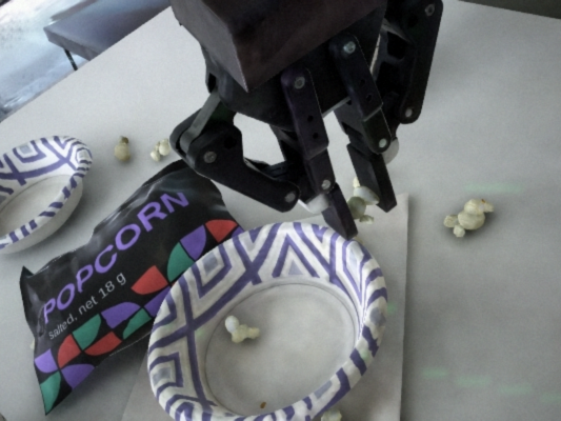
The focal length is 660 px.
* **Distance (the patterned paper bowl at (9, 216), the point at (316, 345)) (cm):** 38.4
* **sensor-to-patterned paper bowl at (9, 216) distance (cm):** 64.6
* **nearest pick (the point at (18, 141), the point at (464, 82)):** point at (464, 82)
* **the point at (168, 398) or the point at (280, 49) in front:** point at (280, 49)
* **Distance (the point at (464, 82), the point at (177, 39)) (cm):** 39.7
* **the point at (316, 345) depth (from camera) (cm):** 40.2
